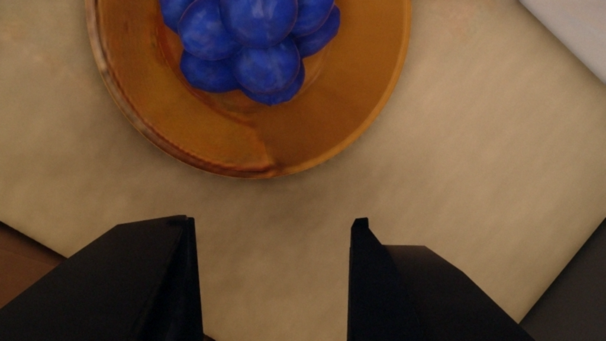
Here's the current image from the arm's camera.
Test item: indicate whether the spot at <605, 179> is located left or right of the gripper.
Right
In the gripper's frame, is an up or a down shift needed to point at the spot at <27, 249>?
Down
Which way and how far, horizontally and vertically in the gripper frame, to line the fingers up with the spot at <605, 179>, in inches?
4.4 in right, then 1.1 in down
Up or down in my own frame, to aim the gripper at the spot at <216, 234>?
Down
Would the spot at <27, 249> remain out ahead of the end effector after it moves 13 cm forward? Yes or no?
No
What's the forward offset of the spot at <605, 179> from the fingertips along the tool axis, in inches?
4.4 in
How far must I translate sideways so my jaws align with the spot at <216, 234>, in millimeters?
23 mm left
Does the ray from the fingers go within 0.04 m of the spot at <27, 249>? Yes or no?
No
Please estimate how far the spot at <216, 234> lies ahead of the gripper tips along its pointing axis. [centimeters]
8.6 cm
